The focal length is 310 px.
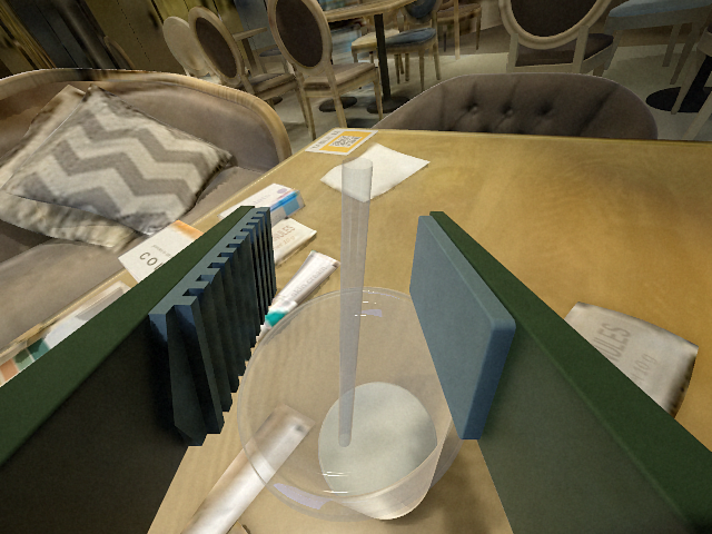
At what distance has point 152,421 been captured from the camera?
0.04m

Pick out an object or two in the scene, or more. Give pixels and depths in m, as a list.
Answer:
- grey zigzag cushion [71, 164]: 0.870 m
- flat white rectangle [393, 165]: 0.473 m
- clear drinking straw [357, 171]: 0.070 m
- qr code card [339, 145]: 0.584 m

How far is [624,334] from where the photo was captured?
219 millimetres

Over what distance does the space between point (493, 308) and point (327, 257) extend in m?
0.30

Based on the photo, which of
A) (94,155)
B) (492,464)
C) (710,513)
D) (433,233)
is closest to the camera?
(710,513)

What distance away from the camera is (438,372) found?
0.06m

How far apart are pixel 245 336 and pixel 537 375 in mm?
49

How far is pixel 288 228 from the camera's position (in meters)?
0.40

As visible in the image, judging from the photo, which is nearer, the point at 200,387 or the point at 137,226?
the point at 200,387

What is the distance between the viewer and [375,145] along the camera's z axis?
1.737ft

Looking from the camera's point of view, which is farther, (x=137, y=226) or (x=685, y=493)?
(x=137, y=226)

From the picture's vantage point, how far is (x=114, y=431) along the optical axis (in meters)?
0.03

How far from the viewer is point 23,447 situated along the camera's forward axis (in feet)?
0.07

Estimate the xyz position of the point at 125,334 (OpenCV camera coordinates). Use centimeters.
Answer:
(-2.4, 0.7, 3.3)

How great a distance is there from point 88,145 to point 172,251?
2.906ft

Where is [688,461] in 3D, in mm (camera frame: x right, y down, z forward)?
(24, 14, 23)

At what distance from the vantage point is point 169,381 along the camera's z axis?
0.126 feet

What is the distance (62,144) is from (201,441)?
123.2 centimetres
